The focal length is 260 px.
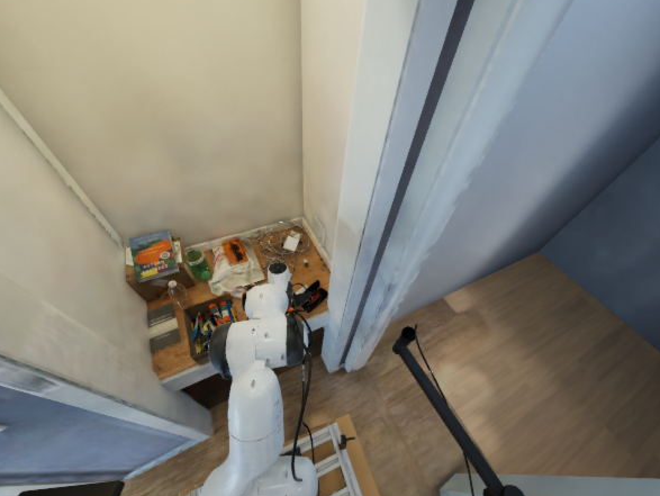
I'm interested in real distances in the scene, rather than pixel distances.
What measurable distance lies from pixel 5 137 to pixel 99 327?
56.0cm

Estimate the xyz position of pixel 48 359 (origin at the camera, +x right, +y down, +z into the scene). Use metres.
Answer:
(-0.590, 0.236, 0.562)

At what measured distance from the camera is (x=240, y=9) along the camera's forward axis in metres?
0.856

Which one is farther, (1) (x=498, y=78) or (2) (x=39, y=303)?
(2) (x=39, y=303)

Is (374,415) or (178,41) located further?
(374,415)

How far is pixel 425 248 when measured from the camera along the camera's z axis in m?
0.812

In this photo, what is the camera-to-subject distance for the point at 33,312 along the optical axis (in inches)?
22.16

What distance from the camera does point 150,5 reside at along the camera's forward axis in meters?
0.772

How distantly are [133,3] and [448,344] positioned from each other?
7.804 ft

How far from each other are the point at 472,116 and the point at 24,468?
1.561m

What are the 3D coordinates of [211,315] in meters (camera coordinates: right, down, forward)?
(-0.523, 0.304, 1.173)

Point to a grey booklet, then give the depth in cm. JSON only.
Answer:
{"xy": [163, 317], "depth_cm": 120.4}

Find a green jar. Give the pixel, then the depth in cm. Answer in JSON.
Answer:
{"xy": [196, 269], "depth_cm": 124.8}

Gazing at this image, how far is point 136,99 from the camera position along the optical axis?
90.4 centimetres

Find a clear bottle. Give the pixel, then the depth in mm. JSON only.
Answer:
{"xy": [175, 292], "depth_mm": 1124}

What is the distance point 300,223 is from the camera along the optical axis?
1.649m

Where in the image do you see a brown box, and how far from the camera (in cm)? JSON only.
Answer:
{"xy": [148, 290], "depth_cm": 120.0}

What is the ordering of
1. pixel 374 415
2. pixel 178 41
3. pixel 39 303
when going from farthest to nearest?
1. pixel 374 415
2. pixel 178 41
3. pixel 39 303

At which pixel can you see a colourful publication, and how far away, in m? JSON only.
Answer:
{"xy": [144, 252], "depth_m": 1.174}

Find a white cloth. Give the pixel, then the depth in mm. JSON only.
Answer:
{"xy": [225, 268], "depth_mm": 1379}

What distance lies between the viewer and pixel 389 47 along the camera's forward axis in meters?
0.442

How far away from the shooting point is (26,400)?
59.7 centimetres

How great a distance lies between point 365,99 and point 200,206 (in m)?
1.022
